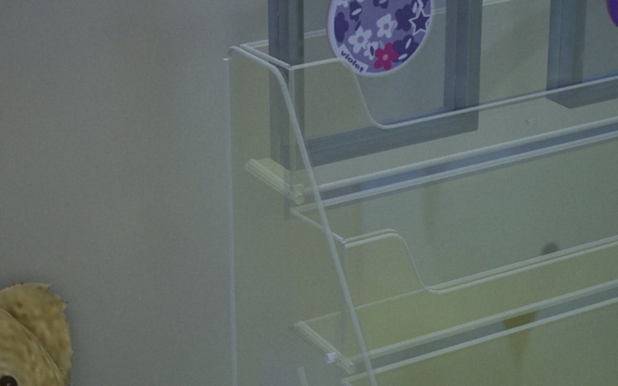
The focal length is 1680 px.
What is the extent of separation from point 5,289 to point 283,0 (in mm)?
218

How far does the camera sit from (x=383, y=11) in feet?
2.518

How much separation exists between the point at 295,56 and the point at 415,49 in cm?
7.0

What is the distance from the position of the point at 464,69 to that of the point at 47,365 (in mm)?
248

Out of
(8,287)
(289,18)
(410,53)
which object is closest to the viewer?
(289,18)

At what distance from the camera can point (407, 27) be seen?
0.777 m

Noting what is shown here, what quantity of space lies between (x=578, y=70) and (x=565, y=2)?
0.035m

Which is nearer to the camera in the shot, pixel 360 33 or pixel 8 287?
pixel 360 33

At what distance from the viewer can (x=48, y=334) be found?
2.772 feet

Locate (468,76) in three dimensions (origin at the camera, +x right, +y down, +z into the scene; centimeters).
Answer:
(7.6, -5.5, 79.7)

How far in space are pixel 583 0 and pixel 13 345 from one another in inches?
12.66

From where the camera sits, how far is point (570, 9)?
0.821m

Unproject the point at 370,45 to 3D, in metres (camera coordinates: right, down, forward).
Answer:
(0.028, -0.068, 0.770)

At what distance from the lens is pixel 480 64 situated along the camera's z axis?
0.799m

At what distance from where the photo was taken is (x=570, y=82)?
0.832 metres

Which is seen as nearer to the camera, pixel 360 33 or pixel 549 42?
pixel 360 33

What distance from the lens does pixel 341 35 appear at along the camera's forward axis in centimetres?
76.1

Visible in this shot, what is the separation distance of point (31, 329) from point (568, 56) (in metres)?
0.299

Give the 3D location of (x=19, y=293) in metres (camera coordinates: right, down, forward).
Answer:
(-0.145, 0.050, 0.839)

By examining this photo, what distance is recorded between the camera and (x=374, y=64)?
0.776 m

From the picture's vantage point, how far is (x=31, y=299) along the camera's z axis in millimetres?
845

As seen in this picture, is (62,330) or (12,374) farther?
(62,330)

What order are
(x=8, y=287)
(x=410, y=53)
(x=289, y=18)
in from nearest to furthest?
(x=289, y=18)
(x=410, y=53)
(x=8, y=287)
